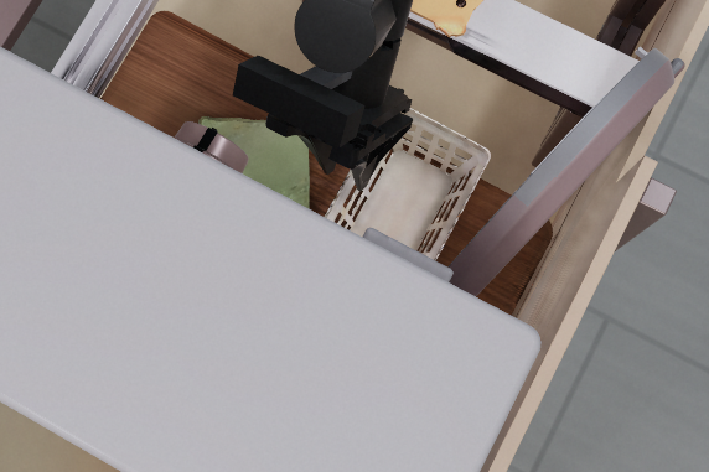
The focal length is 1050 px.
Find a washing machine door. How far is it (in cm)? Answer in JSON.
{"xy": [508, 218], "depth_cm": 64.1}
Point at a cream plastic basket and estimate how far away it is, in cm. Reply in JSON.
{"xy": [409, 200], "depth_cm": 97.3}
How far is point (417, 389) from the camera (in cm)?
46.4
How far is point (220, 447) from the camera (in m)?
0.460
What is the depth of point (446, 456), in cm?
45.7
